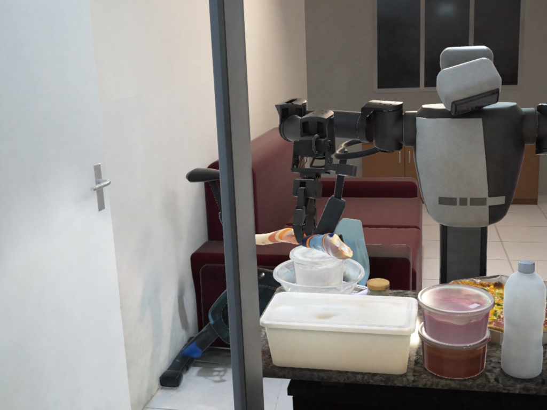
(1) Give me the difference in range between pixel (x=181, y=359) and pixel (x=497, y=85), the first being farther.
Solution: about 155 centimeters
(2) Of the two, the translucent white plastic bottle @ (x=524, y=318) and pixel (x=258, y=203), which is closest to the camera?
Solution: the translucent white plastic bottle @ (x=524, y=318)
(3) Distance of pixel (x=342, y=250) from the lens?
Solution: about 171 centimeters
